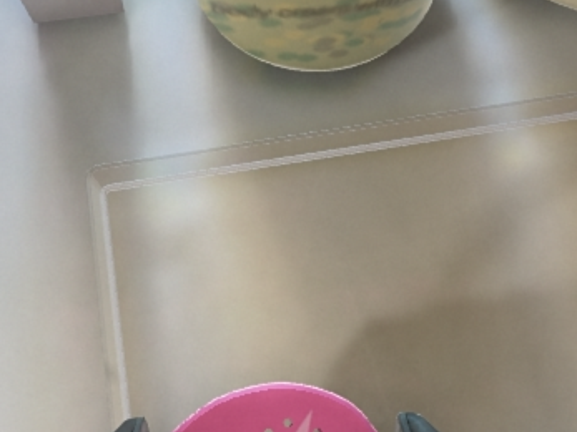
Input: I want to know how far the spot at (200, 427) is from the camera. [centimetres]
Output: 9.2 centimetres
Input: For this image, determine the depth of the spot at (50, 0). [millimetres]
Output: 158 millimetres
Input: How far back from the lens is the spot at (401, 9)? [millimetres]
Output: 145 millimetres
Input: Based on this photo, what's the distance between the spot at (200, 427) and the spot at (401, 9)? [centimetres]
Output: 10.7 centimetres
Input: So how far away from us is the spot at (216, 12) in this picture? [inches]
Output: 6.1 inches
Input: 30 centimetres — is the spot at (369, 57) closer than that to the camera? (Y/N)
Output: Y
